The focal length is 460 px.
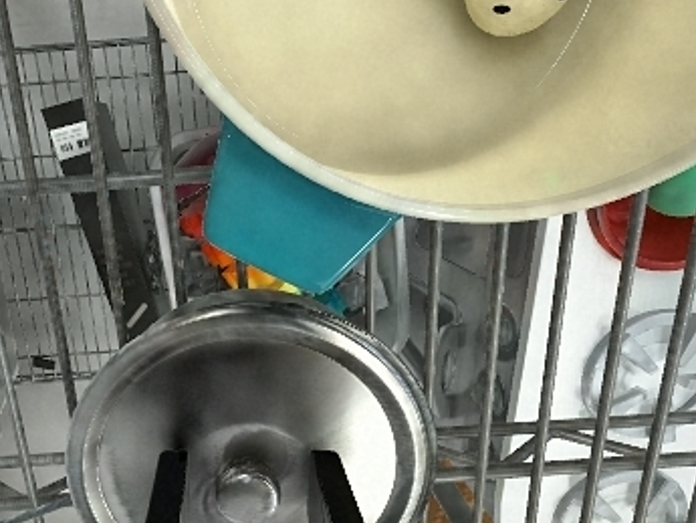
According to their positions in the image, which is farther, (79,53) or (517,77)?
(517,77)

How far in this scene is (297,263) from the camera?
0.276 ft

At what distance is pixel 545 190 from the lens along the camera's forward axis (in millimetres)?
95

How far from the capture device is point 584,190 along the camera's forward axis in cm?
9.1

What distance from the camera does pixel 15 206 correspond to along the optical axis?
2.357 feet

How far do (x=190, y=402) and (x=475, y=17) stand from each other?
116 mm

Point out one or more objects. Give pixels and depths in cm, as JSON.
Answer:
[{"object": "silver pot", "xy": [279, 297], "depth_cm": 12.7}]

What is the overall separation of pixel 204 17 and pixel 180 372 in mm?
91

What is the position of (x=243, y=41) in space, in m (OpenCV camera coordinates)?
(-0.030, -0.058, 0.119)

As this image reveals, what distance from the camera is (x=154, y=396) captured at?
0.11m

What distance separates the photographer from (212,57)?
116mm

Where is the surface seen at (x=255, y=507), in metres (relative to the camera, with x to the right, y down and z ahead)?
(-0.025, 0.062, 0.113)

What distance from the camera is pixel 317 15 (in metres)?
0.12

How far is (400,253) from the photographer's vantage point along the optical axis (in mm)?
642

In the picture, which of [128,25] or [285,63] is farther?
[128,25]

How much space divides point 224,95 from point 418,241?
2.251 ft

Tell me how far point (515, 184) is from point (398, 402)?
5.9 cm
